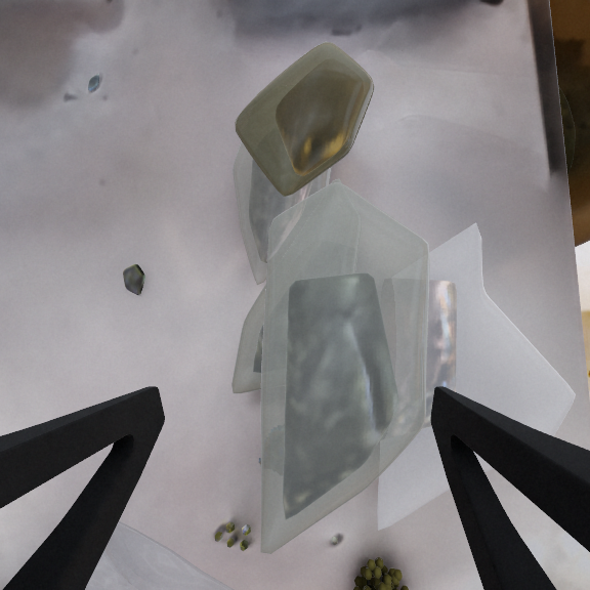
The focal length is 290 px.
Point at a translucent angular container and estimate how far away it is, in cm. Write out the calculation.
Position in the image: (376, 339)
Edge pixels: (340, 505), (349, 188)
Apparent size = sqrt((349 - 340)^2 + (505 - 188)^2) = 317 px
Real size ≈ 14.7 cm
Distance = focal length * real size / apparent size = 290 * 14.7 / 317 = 13.4 cm
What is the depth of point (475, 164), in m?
0.201
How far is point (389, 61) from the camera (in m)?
0.214
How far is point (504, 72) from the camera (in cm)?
21.2
